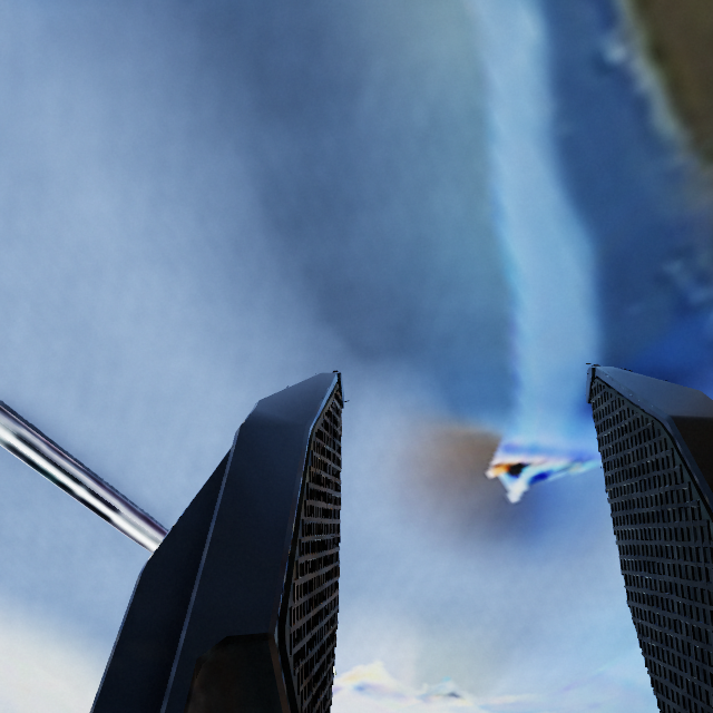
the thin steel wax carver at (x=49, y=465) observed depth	0.140 meters
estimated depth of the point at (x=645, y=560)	0.079 meters
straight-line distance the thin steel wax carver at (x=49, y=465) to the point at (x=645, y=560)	0.107 meters
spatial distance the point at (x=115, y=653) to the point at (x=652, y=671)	0.054 meters
